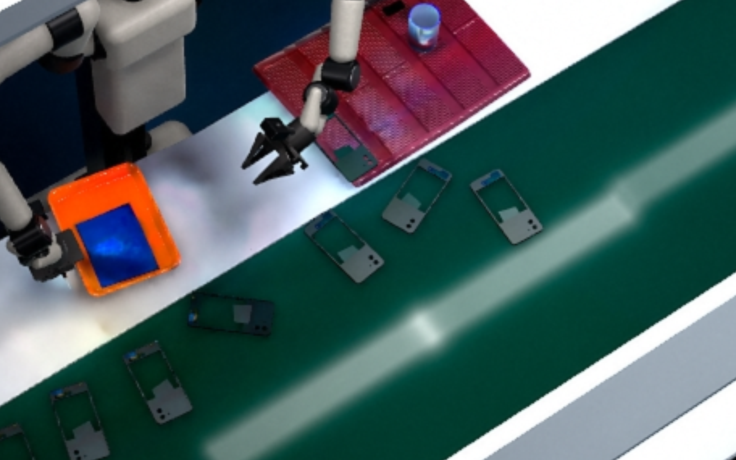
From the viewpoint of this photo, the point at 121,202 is 15.3 feet away.
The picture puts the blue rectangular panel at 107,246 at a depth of 15.1 feet.
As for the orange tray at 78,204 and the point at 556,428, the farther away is the orange tray at 78,204.
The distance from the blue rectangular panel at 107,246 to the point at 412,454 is 2.4 feet.
